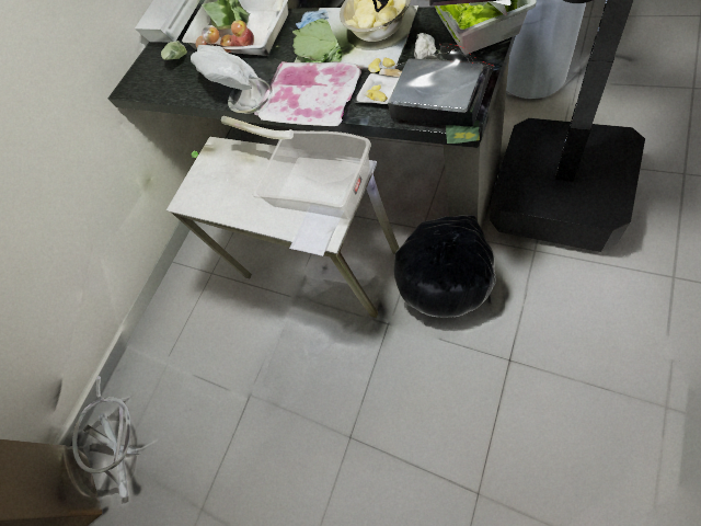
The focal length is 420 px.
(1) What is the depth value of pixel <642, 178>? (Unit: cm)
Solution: It's about 226 cm away.
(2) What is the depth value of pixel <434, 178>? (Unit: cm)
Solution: It's about 259 cm away.
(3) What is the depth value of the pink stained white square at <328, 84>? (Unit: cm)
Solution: It's about 176 cm away.
